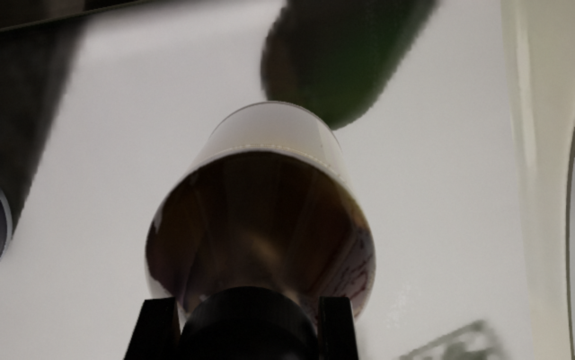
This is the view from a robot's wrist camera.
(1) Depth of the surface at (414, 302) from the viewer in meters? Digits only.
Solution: 0.362
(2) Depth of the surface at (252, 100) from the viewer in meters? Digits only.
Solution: 0.332
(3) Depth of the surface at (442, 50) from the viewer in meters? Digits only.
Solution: 0.326
